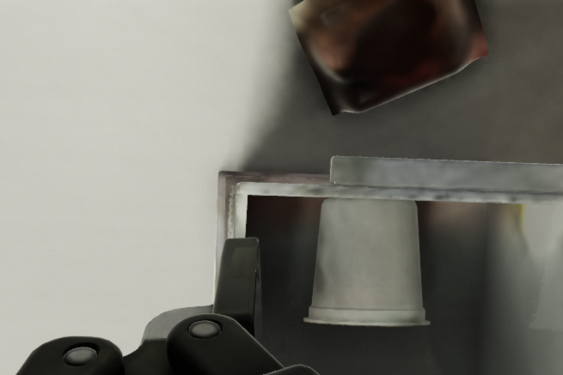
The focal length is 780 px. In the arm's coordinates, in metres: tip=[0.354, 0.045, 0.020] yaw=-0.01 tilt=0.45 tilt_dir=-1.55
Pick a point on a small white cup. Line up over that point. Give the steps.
Small white cup: at (377, 275)
Spot straight below the gripper: (394, 195)
Offset right in the image ≈ 0.006 m (measured parallel to the ground, though from here the point appears left of the landing spot)
Offset up in the image ≈ -0.077 m
Image right, in the arm's axes = (cos(yaw), sin(yaw)) = (cos(-0.01), sin(-0.01)) = (1.000, -0.010)
Image up, in the arm's axes = (-sin(yaw), cos(yaw)) = (0.010, 1.000)
Move = offset right × image right + offset up × image up = 0.006 × (1.000, -0.010) + (-0.077) × (0.010, 1.000) = (0.005, -0.077) m
Target = tip + move = (0.354, 0.045) + (0.005, -0.077) = (0.359, -0.032) m
Length of the move = √(0.005² + (-0.077)²) = 0.077 m
Lined up already (within 0.02 m)? 0.077 ≥ 0.02, so no
